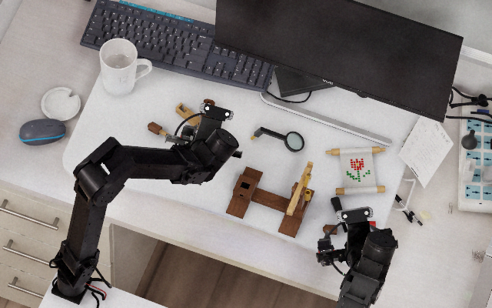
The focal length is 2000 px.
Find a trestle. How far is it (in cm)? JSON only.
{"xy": [289, 222], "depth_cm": 435.3}
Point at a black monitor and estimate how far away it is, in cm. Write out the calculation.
Location: (320, 41)
Endpoints: (215, 21), (448, 99)
Size in the image = sqrt((448 - 215)^2 + (99 - 21)^2) = 246 px
Actual size ≈ 54.3 cm
Distance = focal length * actual size / size in the image = 2000 * 54.3 / 246 = 441.5 cm
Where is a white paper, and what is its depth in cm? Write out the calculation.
Location: (413, 152)
Endpoints: (405, 137), (441, 162)
Size in the image = sqrt((441 - 405)^2 + (162 - 137)^2) = 44 px
Actual size ≈ 9.9 cm
Distance = focal length * actual size / size in the image = 2000 * 9.9 / 44 = 450.0 cm
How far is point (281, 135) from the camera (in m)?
4.438
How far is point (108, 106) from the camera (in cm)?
449.4
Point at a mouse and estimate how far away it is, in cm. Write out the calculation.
Location: (36, 135)
Endpoints: (18, 134), (65, 128)
Size in the image = sqrt((65 - 18)^2 + (134 - 128)^2) = 47 px
Actual size ≈ 10.7 cm
Distance = focal length * actual size / size in the image = 2000 * 10.7 / 47 = 455.3 cm
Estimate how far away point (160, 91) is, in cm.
452.0
